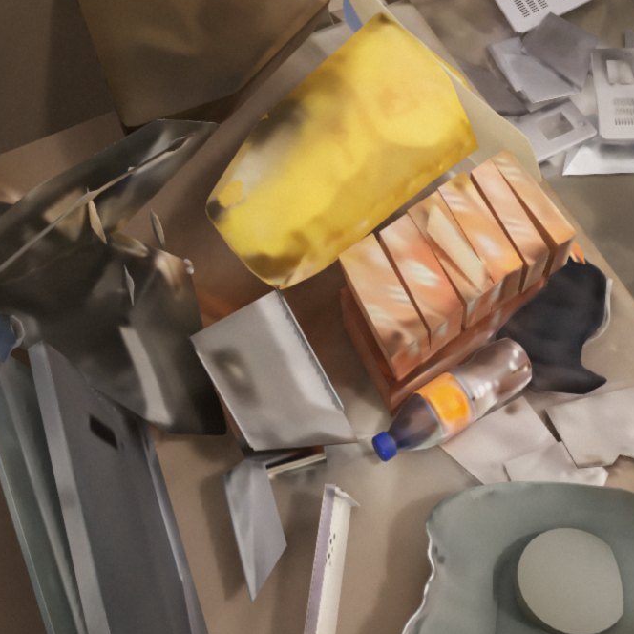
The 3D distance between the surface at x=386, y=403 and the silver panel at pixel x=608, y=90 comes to 1461 mm.
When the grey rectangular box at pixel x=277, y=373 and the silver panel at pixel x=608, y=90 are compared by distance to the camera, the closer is the grey rectangular box.
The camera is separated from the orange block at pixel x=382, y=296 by 750 mm.
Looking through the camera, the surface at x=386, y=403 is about 836 mm away.
